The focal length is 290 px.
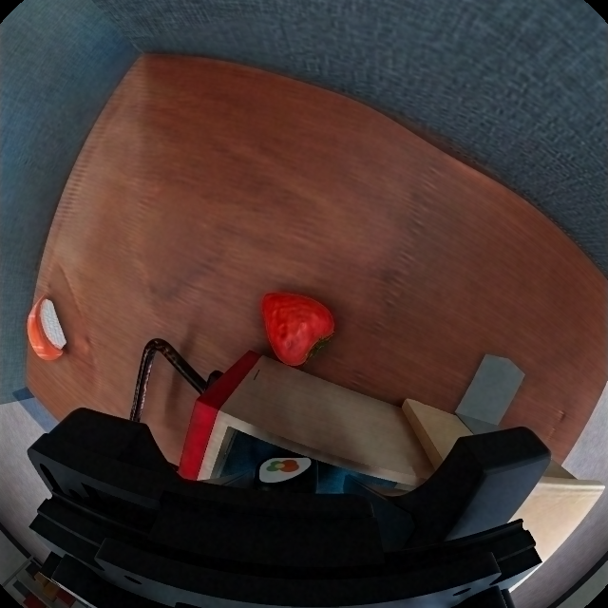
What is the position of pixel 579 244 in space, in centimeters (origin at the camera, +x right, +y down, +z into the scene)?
(25.1, -5.4, 17.0)

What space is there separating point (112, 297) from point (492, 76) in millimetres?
302

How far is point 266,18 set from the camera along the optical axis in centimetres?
11.5

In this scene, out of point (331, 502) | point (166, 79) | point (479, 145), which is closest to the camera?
point (331, 502)

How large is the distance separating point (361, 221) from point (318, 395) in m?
0.115

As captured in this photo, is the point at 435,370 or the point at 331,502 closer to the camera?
the point at 331,502

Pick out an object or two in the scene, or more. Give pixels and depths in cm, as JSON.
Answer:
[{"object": "red strawberry", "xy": [293, 330], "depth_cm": 15.2}]

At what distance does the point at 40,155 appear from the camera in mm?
178

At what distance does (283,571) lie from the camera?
2.3 cm

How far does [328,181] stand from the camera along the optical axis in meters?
0.182

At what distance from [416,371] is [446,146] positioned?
17.5 cm

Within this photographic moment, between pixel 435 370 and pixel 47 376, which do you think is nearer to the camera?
pixel 435 370

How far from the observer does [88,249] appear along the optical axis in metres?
0.199

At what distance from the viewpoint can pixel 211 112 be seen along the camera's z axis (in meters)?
0.182

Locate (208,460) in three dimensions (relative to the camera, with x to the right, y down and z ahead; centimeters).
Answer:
(-4.4, 7.1, 11.2)

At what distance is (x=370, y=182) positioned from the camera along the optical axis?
0.180 m

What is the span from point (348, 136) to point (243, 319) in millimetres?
151

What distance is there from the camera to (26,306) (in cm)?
23.4
